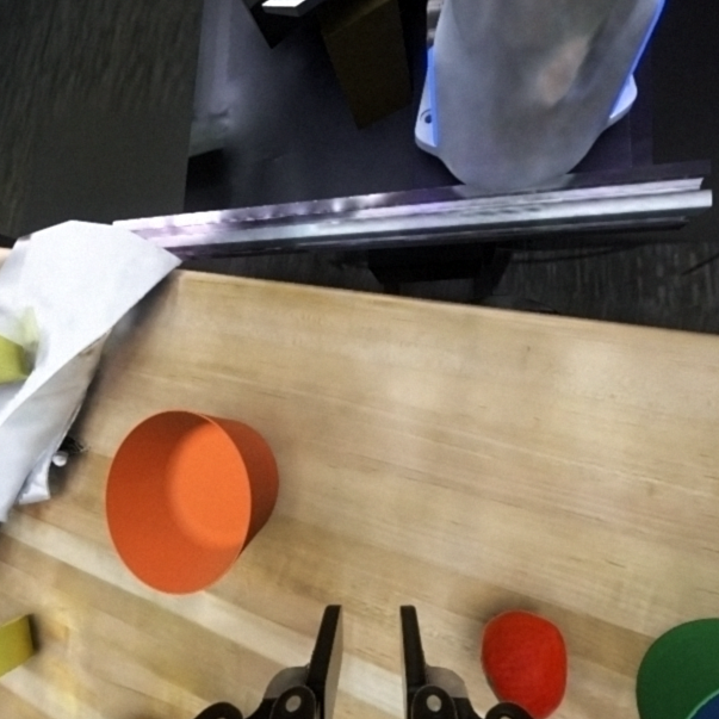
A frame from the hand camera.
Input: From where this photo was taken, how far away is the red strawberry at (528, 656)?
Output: About 14.5 cm
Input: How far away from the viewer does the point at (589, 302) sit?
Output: About 102.6 cm
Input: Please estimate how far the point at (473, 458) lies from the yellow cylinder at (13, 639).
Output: About 43.1 cm
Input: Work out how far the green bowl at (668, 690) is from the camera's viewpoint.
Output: About 13.0 cm
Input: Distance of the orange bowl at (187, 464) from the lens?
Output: About 26.7 cm
